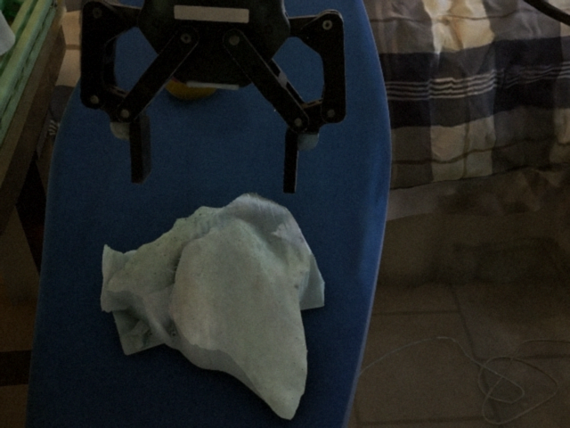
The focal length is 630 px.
The real-world distance between the cloth seen at <158, 293> and pixel <141, 284> is approximately 0.013 m.
Measured point to point, pixel <2, 292> and pixel <306, 301> are 1.455 m apart.
Pixel <330, 92> lies at a distance from pixel <154, 207> of about 0.233 m.
In this image, the depth of the cloth seen at <158, 293> is roughly 0.400 m.
The real-world distance between pixel <176, 18> and pixel <558, 45> is approximately 1.195 m.
